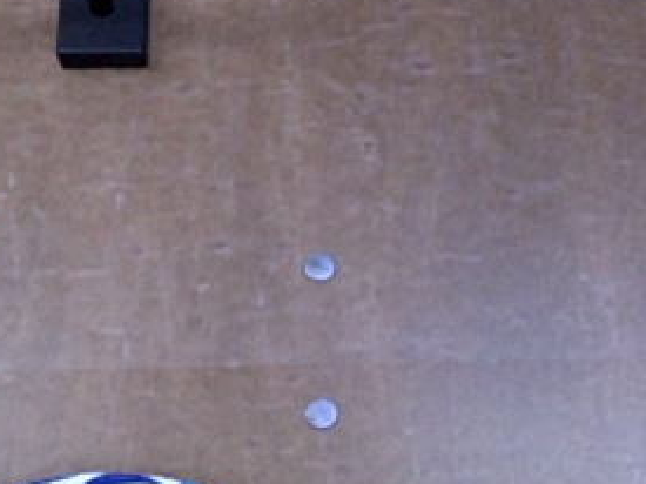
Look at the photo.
<question>Checking: how far is the surface at x=576, y=102 from my camera right now?</question>
<answer>Approx. 51.2 centimetres</answer>
<question>how far away is the surface at x=191, y=273 from the camera in this shot</question>
<answer>Approx. 48.0 centimetres</answer>
<question>is the surface at x=496, y=388 closer than 20 centimetres to the camera</question>
<answer>No</answer>
